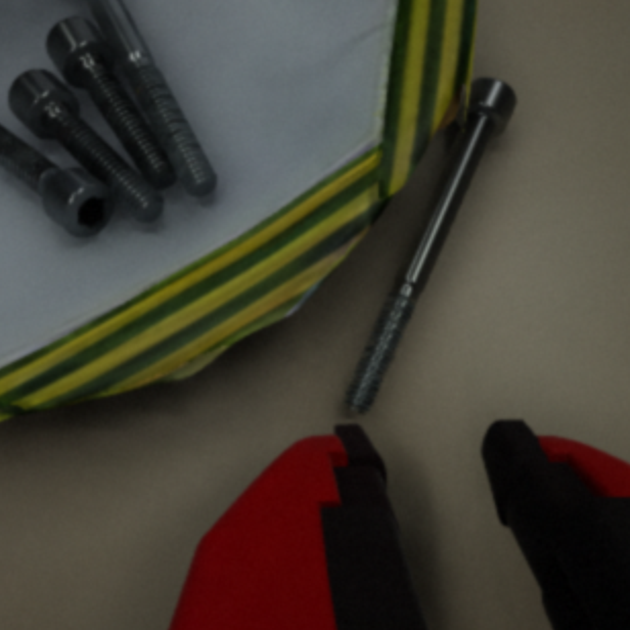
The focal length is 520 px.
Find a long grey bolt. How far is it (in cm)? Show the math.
Pixel: (496, 95)
Edges: (355, 412), (498, 80)
Size in pixels = √((498 - 355)² + (412 - 80)²) = 361 px
Actual size ≈ 6.6 cm
Distance = focal length × actual size / size in pixels = 520 × 6.6 / 361 = 9.5 cm
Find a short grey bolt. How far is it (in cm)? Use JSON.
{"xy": [60, 191], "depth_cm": 8.2}
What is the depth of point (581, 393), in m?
0.10
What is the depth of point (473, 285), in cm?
10.2
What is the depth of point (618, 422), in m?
0.10
